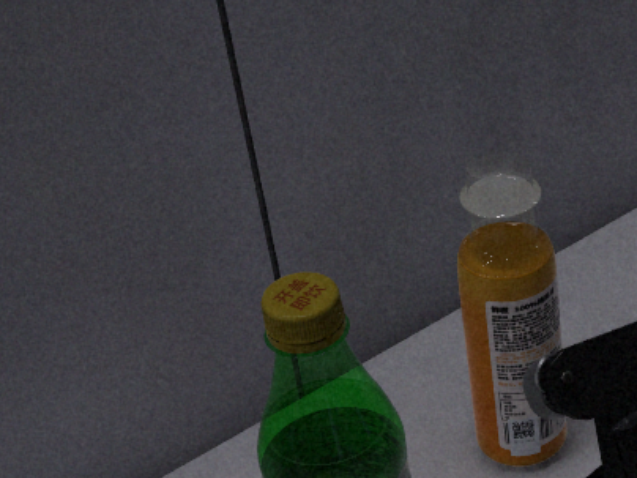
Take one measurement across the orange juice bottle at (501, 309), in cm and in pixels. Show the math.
Physical span ≈ 5.1 cm
Opposite edges: (462, 312), (559, 305)
Apparent span = sqrt((559 - 462)^2 + (312 - 305)^2) = 97 px
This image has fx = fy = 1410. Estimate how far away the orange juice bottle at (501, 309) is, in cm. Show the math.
Depth = focal length * physical span / apparent span = 1410 * 5.1 / 97 = 74.1 cm
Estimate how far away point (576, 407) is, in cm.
53.8
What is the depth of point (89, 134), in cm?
68.4
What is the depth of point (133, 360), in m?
0.77
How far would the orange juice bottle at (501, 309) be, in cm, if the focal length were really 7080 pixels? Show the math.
Depth = focal length * physical span / apparent span = 7080 * 5.1 / 97 = 372.2 cm
